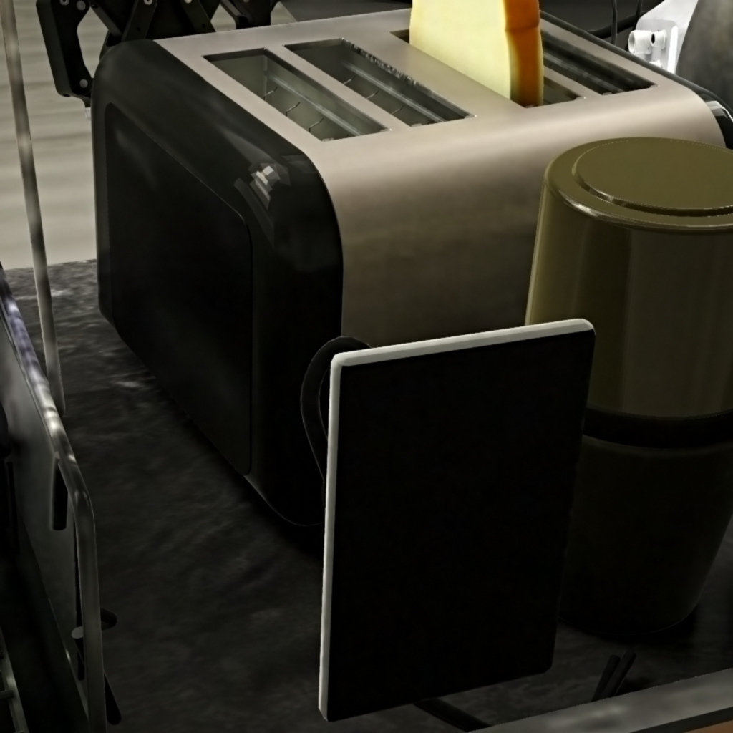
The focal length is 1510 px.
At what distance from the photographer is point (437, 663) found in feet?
1.40

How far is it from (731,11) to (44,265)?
54.1 cm

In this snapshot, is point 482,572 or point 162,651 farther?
point 162,651

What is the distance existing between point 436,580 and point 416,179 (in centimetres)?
30.8

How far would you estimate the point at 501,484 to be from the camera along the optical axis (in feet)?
1.32

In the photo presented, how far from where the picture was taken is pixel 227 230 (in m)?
0.69

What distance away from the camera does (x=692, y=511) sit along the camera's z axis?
25.09 inches

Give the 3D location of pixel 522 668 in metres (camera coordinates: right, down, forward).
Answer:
(0.045, 0.088, 0.440)

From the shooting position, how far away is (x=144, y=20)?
882 millimetres

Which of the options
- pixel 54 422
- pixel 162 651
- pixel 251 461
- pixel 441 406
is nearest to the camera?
pixel 441 406

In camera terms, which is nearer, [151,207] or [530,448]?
[530,448]

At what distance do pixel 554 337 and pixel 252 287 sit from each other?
0.31 metres

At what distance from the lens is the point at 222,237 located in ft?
2.29

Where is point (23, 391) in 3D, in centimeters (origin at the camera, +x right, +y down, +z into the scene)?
(-13.0, 1.0, 57.2)

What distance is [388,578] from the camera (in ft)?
1.33

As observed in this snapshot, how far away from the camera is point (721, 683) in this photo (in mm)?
501

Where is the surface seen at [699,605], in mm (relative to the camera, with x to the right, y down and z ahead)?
(156, 111, 706)

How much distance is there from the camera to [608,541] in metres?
0.65

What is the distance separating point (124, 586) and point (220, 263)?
0.514 ft

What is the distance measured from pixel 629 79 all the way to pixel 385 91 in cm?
13.0

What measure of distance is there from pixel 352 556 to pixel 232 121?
36.0 centimetres

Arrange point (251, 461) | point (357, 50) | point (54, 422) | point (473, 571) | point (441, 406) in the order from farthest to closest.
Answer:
point (357, 50)
point (251, 461)
point (54, 422)
point (473, 571)
point (441, 406)

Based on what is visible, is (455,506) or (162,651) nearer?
(455,506)
